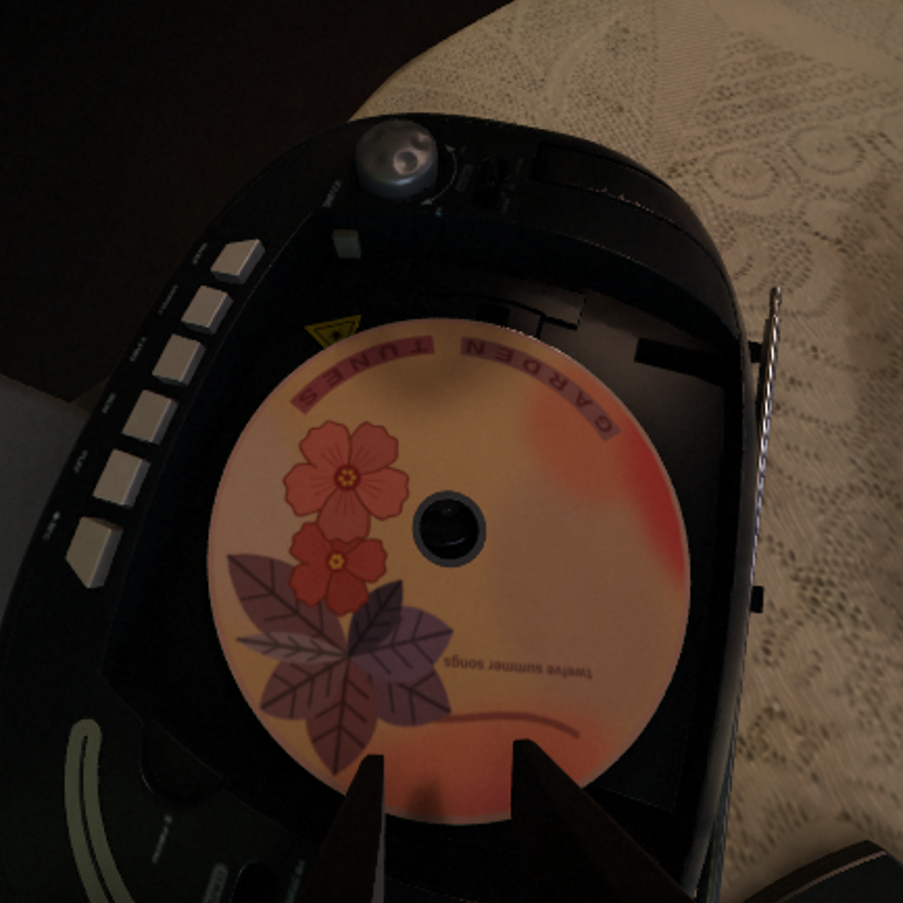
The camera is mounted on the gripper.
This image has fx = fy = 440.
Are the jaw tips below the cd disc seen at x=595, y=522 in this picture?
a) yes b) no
a
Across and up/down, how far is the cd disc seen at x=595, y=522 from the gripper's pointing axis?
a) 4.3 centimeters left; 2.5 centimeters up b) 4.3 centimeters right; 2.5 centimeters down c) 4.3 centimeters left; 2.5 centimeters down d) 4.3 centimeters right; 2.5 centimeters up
d
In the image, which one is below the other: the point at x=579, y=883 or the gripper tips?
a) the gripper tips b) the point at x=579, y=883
b
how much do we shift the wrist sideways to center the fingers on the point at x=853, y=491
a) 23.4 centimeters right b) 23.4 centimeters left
a
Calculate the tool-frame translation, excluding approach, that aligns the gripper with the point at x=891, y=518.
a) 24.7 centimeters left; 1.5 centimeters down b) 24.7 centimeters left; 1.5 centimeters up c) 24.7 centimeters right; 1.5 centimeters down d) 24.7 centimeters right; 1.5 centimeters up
c
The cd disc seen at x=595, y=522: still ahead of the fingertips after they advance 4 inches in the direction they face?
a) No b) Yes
a
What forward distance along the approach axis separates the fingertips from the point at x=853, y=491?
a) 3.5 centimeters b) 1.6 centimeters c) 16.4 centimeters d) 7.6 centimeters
c
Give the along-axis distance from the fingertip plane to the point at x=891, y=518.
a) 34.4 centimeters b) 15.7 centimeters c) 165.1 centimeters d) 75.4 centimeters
b
